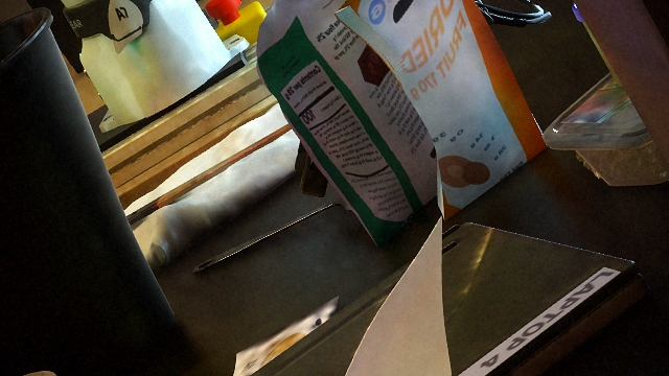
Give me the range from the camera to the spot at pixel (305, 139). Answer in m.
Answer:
2.03 m
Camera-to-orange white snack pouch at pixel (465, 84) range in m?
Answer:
2.01 m
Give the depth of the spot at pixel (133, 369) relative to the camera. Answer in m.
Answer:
2.13 m
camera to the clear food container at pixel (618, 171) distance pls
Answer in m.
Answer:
1.83 m
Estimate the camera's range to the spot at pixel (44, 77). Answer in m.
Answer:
2.08 m
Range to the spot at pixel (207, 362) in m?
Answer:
2.03 m
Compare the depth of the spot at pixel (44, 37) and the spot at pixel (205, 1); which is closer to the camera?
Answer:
The spot at pixel (44, 37)
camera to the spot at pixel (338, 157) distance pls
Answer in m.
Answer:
2.04 m
